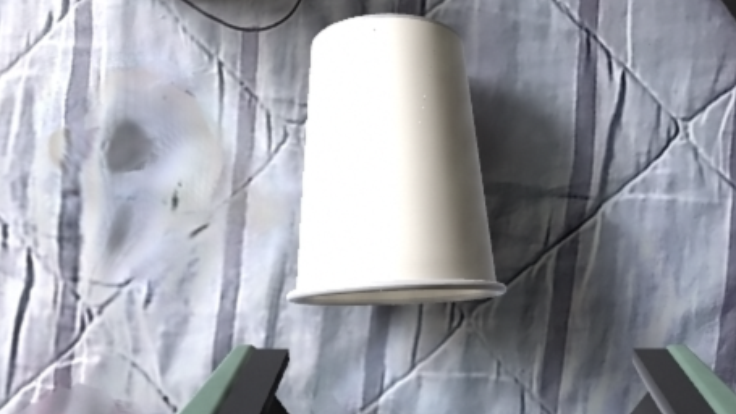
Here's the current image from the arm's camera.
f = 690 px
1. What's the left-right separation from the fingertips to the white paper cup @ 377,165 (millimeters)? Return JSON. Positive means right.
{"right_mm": -22}
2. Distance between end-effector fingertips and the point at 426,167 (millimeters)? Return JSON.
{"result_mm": 64}
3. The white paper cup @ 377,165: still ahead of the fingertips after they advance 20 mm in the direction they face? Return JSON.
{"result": true}
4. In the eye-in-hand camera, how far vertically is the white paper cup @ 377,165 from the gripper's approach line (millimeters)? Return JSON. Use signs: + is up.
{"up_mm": 40}
